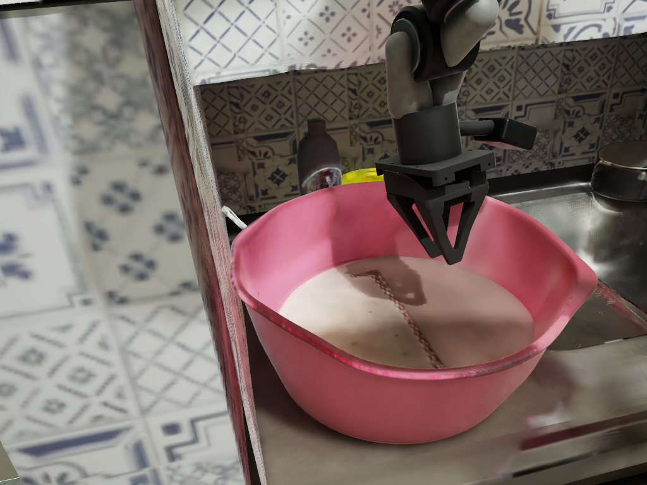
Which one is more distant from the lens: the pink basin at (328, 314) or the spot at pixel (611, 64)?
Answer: the spot at pixel (611, 64)
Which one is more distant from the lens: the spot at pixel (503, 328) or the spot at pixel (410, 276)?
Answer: the spot at pixel (410, 276)
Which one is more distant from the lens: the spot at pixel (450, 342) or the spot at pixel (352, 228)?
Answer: the spot at pixel (352, 228)
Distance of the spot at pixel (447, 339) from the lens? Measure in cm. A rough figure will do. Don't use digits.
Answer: fifty-one centimetres
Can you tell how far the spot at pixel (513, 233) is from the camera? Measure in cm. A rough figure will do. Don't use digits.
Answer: fifty-six centimetres
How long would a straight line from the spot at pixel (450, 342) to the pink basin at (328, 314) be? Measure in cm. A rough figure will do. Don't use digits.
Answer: thirteen centimetres
